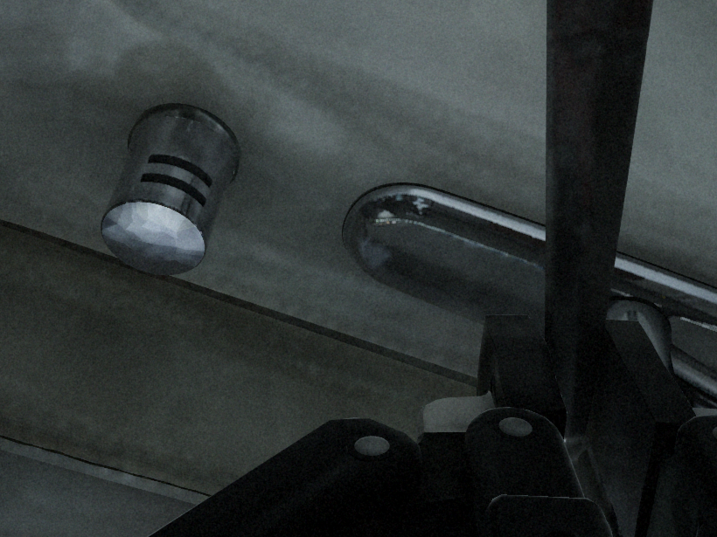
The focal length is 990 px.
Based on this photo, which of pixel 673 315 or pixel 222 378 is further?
pixel 222 378

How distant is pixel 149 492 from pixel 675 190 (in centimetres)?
27.1

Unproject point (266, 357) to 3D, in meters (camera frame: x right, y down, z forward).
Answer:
(-0.047, 0.045, 0.501)

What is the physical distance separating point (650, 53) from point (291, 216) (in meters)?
0.185

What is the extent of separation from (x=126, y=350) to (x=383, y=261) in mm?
138

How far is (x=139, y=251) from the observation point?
1.233 ft

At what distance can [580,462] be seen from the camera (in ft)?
1.249

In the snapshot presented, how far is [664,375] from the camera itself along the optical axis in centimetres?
14.4

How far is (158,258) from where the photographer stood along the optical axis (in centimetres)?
37.7

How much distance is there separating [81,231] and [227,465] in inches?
4.93

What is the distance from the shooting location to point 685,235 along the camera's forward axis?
41.8 cm

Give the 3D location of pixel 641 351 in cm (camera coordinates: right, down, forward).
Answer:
(4.3, 1.3, 15.1)

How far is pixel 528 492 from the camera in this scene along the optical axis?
10.8cm

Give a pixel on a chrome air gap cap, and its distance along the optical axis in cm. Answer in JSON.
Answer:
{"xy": [179, 183], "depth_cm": 36.6}

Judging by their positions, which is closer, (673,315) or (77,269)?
(673,315)

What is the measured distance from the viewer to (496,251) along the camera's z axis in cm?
41.2

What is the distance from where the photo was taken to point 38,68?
0.385 metres

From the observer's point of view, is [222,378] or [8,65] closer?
[8,65]
